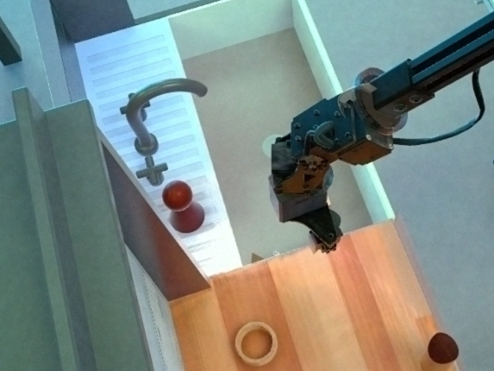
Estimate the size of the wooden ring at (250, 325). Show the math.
Real size ≈ 4.1 cm
Edge pixels: (256, 322), (256, 365)
Apparent size = 365 − 322 = 43 px
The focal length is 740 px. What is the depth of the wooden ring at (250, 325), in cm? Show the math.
Depth = focal length × real size / apparent size = 740 × 4.1 / 43 = 70.6 cm
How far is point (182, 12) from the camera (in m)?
0.916
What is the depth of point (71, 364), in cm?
33.5
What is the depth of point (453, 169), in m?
1.386
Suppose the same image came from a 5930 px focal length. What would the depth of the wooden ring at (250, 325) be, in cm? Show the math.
Depth = focal length × real size / apparent size = 5930 × 4.1 / 43 = 565.4 cm
